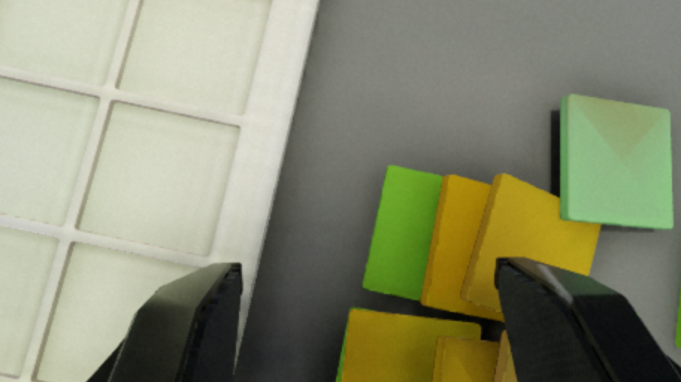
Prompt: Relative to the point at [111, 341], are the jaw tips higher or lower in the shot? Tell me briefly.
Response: In the shot, the jaw tips appear higher than the point at [111, 341].

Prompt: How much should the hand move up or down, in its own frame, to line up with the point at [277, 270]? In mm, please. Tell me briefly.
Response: It's 15mm down.

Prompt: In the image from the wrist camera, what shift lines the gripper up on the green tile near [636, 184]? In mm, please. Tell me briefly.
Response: 58mm right and 2mm up, roughly.

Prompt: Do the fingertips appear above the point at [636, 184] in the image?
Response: No.

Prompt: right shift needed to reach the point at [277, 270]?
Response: No

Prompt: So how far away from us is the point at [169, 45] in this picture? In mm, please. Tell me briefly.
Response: Estimated at 143mm.

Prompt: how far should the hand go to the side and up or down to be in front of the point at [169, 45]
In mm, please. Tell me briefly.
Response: 42mm left and 28mm up in the gripper's own frame.

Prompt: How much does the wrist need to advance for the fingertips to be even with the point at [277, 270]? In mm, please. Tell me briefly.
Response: The point at [277, 270]: 25mm.

